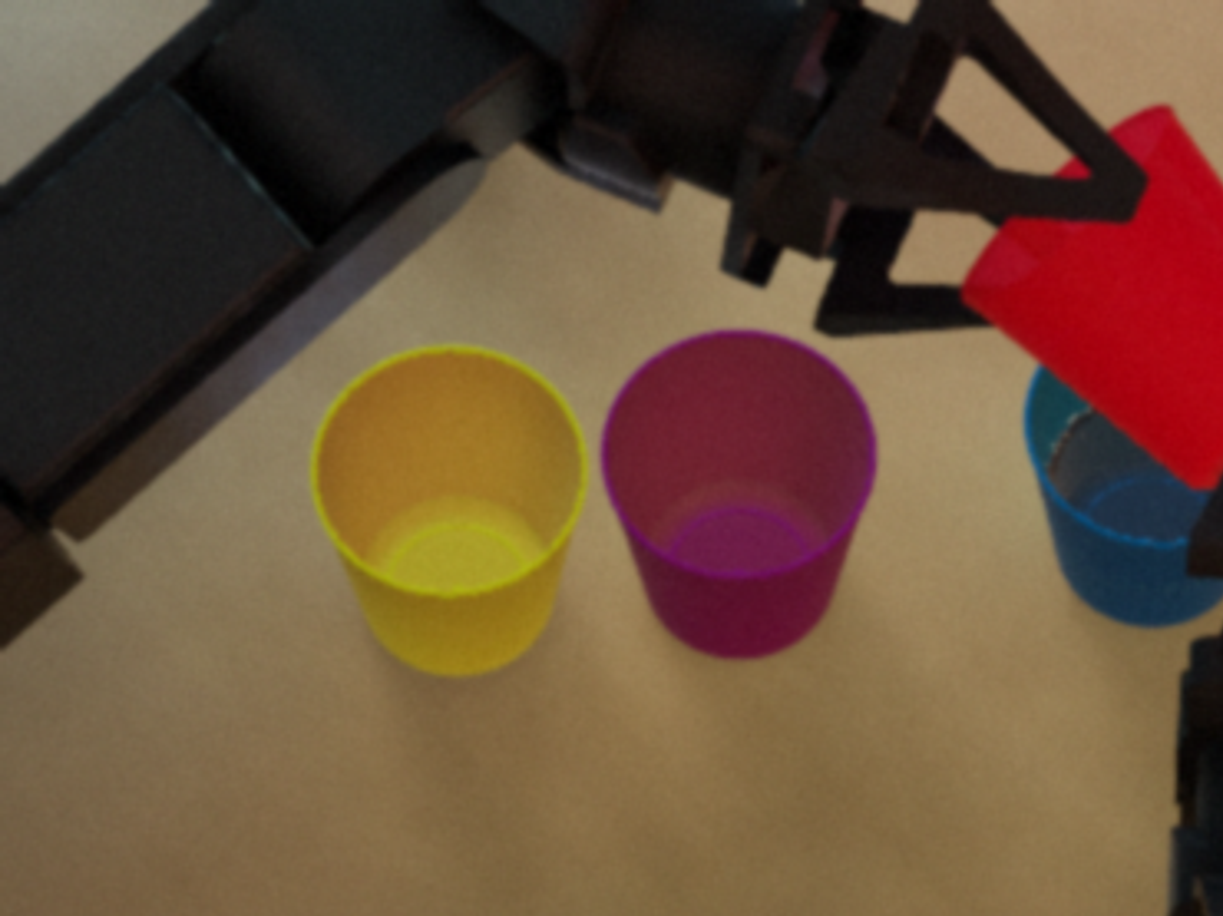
### With the gripper opened to 0.2 feet, will the yellow plastic cup near (454, 510) fit between the fingers? Write 1 for yes and 0 for no.
0

### Quick one: depth of the yellow plastic cup near (454, 510) in feet? A rough figure will do. Say it as you would aloud.
Nine feet

### Compute the depth of the purple plastic cup near (742, 434) in camera coordinates. Report lengths in feet. A rough figure will do. Say it as you would aloud.
Nine feet

### Does the purple plastic cup near (742, 434) have a width larger than 0.4 feet? Write 1 for yes and 0 for no.
0

